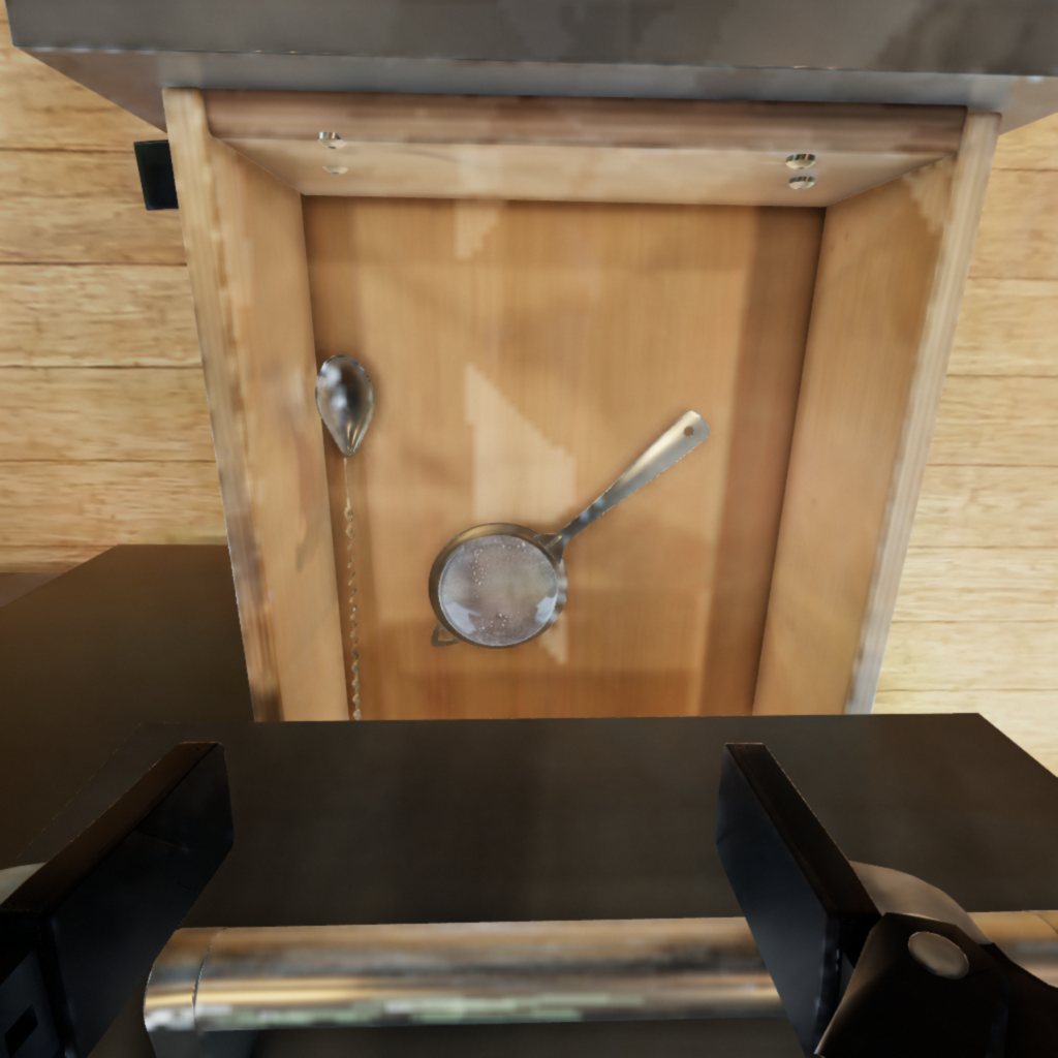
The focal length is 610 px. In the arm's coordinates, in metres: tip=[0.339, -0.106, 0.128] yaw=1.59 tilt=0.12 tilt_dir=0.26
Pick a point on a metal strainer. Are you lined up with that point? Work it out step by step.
Metal strainer: pixel (473, 581)
Going straight down, the gripper lands at: (499, 486)
Gap right in the image ~ -0.014 m
Gap up in the image ~ -0.048 m
Image right, in the arm's axes = (cos(yaw), sin(yaw)) = (cos(1.59), sin(1.59)) = (-0.019, 1.000)
Image up, in the arm's axes = (-sin(yaw), cos(yaw)) = (-1.000, -0.019)
Move = gap right * image right + gap up * image up = -0.014 * (-0.019, 1.000) + (-0.048) * (-1.000, -0.019) = (0.048, -0.013) m
Target = tip + move = (0.339, -0.106) + (0.048, -0.013) = (0.387, -0.119) m
Length of the move = sqrt(0.048**2 + (-0.013)**2) = 0.050 m
Lined up (within 0.02 m)? 0.050 >= 0.02, so no
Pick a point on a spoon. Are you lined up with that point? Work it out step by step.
Spoon: pixel (338, 377)
Going straight down, the gripper lands at: (499, 486)
Gap right in the image ~ -0.075 m
Gap up in the image ~ 0.057 m
Image right, in the arm's axes = (cos(yaw), sin(yaw)) = (cos(1.59), sin(1.59)) = (-0.019, 1.000)
Image up, in the arm's axes = (-sin(yaw), cos(yaw)) = (-1.000, -0.019)
Move = gap right * image right + gap up * image up = -0.075 * (-0.019, 1.000) + 0.057 * (-1.000, -0.019) = (-0.056, -0.076) m
Target = tip + move = (0.339, -0.106) + (-0.056, -0.076) = (0.283, -0.182) m
Length of the move = sqrt((-0.056)**2 + (-0.076)**2) = 0.094 m
Lined up (within 0.02 m)? 0.094 >= 0.02, so no
